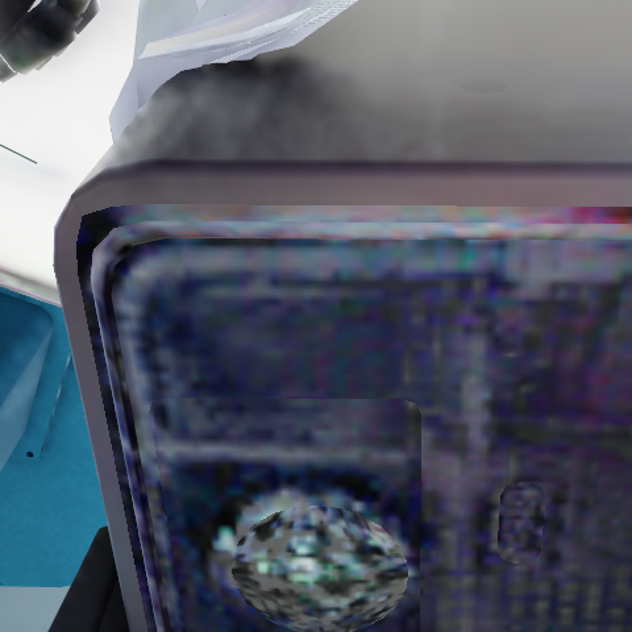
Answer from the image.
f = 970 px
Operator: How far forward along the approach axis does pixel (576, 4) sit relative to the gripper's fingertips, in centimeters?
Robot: approximately 3.9 centimeters
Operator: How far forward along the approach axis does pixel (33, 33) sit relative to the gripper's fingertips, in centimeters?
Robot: approximately 11.7 centimeters
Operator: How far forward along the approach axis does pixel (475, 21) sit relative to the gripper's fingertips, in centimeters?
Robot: approximately 3.0 centimeters
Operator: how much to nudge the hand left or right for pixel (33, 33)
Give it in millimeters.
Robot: 85 millimeters left
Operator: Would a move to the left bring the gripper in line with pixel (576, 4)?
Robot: no
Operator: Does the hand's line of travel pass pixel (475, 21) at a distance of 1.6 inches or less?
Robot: no
